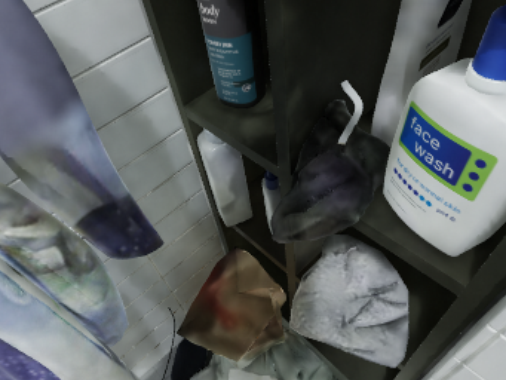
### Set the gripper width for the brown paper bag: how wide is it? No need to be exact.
20 centimetres

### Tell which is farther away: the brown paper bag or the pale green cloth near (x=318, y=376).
The pale green cloth

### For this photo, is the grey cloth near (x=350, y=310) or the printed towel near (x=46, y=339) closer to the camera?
The printed towel

